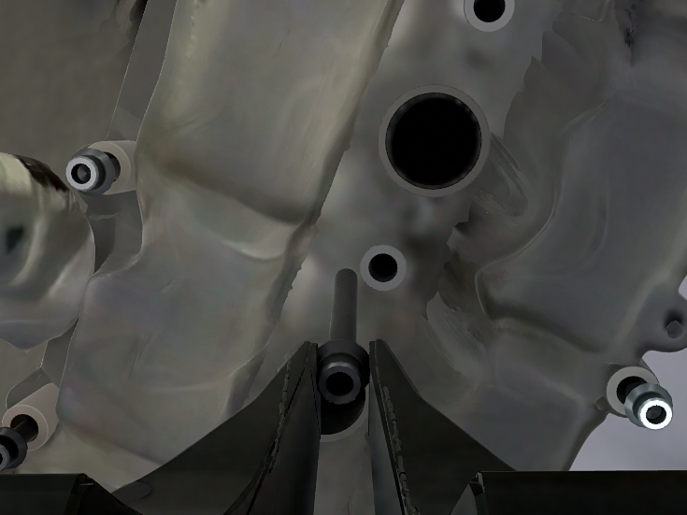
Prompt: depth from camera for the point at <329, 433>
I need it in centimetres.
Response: 22.6 cm

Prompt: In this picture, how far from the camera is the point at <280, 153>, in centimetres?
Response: 19.6 cm

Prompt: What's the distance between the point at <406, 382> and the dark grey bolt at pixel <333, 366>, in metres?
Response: 0.023 m

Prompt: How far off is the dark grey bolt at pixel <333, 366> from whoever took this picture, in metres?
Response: 0.135 m

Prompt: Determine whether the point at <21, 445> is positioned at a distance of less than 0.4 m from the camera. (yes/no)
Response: yes

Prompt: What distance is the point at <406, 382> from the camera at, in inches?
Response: 4.5 in

